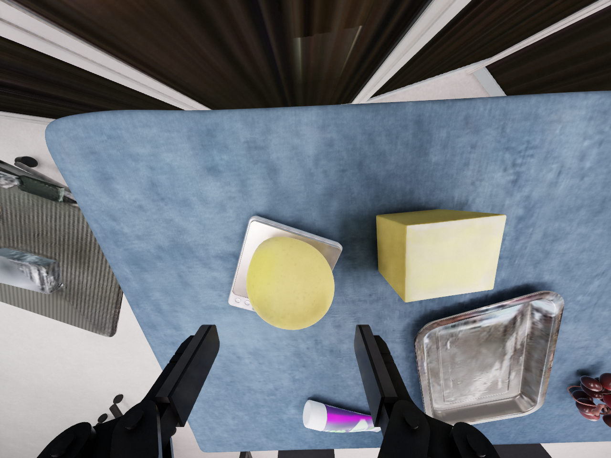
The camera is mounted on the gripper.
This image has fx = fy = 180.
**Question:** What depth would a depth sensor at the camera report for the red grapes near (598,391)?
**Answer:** That's 0.277 metres.

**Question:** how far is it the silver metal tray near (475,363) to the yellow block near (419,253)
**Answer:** Around 0.296 metres, point to point.

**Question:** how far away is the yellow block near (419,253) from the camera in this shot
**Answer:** Its depth is about 0.140 metres.

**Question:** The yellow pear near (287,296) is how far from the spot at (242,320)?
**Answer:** Somewhere around 0.166 metres.

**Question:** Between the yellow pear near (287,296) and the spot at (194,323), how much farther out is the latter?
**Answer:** Something like 0.126 metres.

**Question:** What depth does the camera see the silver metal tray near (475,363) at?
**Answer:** Roughly 0.281 metres.

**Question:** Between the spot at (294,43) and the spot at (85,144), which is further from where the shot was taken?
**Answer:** The spot at (294,43) is further away.

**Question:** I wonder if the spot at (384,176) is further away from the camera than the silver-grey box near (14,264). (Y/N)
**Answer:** N

